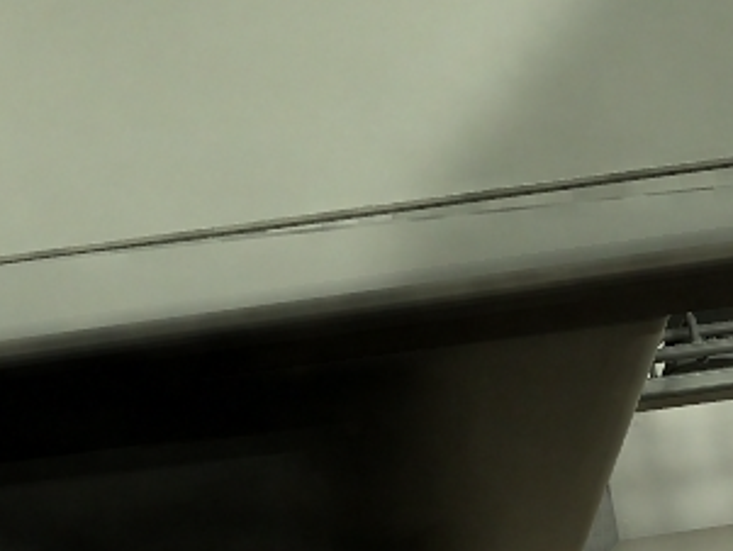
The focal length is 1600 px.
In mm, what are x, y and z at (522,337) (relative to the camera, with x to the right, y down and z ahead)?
(26, 10, 269)

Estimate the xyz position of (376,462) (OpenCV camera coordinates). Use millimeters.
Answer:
(2, 39, 339)

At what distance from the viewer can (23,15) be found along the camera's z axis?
0.852 ft

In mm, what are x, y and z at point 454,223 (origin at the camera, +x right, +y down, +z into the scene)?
(13, -8, 242)

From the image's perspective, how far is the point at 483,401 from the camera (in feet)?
0.997

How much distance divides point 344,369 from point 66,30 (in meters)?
0.073

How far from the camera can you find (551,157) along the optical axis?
0.807 feet

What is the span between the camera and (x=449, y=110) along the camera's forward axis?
9.83 inches

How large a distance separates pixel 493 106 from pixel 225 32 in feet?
0.147

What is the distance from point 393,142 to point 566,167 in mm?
27

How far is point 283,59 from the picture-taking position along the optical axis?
10.01 inches

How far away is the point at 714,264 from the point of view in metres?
0.245

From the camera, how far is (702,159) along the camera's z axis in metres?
0.244

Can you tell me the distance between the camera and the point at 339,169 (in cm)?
24.7

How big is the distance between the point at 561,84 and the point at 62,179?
79 millimetres

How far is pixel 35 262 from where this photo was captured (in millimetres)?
244

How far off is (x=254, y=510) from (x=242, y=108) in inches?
5.60
